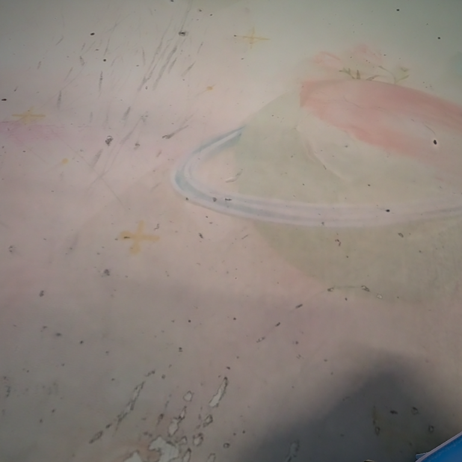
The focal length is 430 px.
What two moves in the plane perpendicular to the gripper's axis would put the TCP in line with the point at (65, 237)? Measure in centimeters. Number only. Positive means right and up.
-10.0, -2.0

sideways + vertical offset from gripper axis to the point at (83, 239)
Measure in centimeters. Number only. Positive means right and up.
-8.9, -2.1

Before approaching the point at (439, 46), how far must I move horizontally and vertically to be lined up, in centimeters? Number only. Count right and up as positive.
19.1, 9.1

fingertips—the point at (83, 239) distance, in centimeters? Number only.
20.2

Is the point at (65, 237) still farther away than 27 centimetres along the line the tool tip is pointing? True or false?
False.

